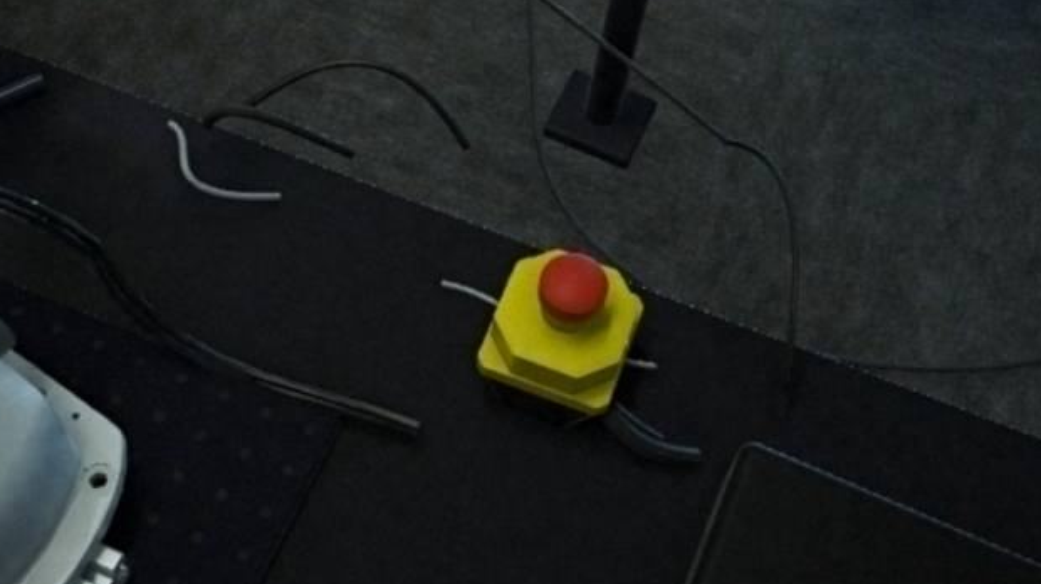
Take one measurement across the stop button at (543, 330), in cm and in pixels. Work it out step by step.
Real span ≈ 7.4 cm
Edge pixels: (495, 312), (624, 360)
Span in the image = √((624 − 495)² + (360 − 312)²) = 138 px
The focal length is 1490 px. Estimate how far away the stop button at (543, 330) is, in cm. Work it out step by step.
Depth = focal length × real span ÷ span in the image = 1490 × 7.4 ÷ 138 = 79.9 cm
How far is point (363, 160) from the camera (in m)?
1.930
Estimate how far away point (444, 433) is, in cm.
83.0
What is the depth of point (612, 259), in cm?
187.9
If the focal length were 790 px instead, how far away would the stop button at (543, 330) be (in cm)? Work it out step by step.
Depth = focal length × real span ÷ span in the image = 790 × 7.4 ÷ 138 = 42.4 cm
